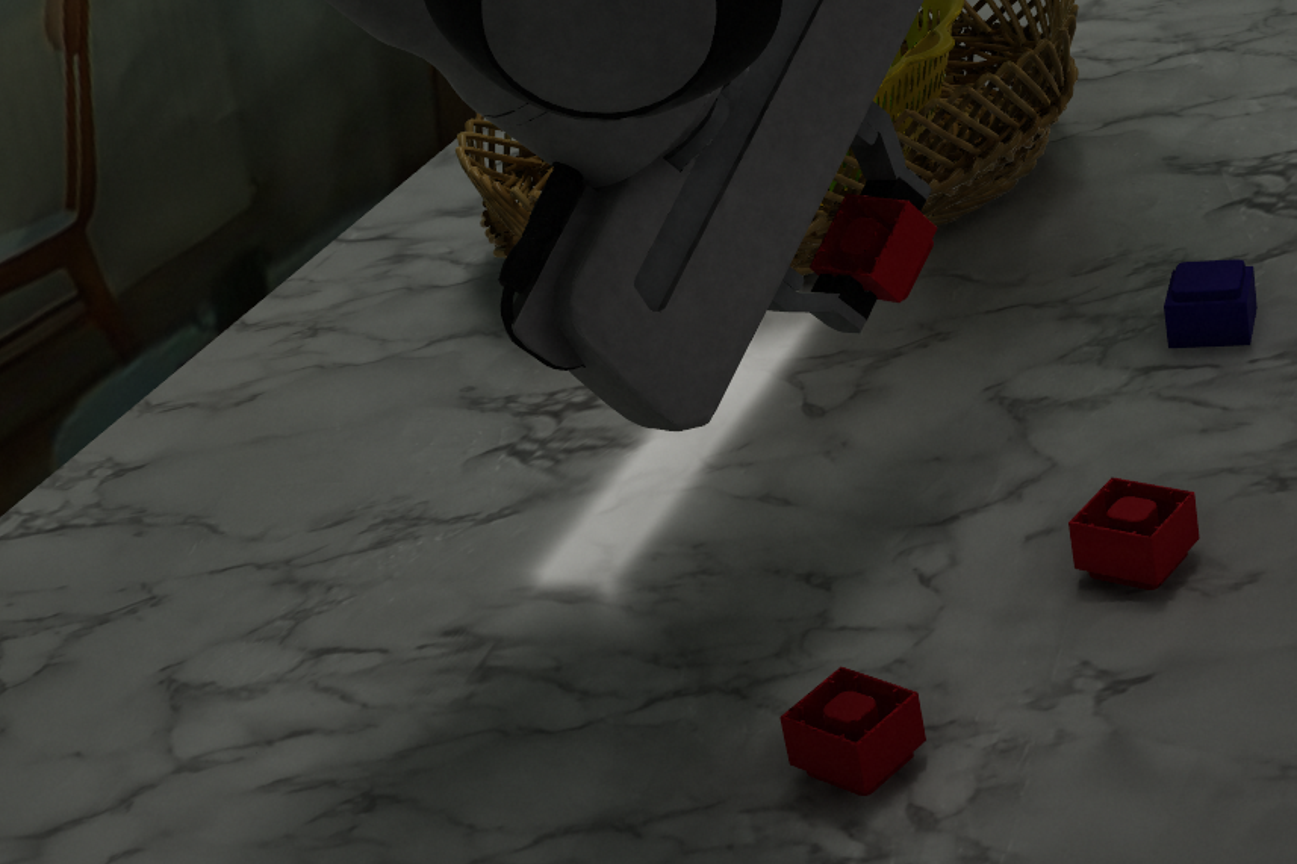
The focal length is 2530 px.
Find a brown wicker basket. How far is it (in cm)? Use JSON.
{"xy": [957, 167], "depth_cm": 112.0}
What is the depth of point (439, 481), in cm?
104.4
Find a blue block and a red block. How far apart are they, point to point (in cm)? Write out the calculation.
Blue block: pixel (1200, 315), depth ≈ 99.5 cm
Red block: pixel (877, 245), depth ≈ 90.9 cm
Offset in the image plane ≈ 14.1 cm
Depth offset = 99.5 − 90.9 = 8.6 cm
Total distance = √(offset in the image plane² + depth offset²) = √(14.1² + 8.6²) = 16.5 cm
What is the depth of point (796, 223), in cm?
88.1
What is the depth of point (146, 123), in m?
1.51
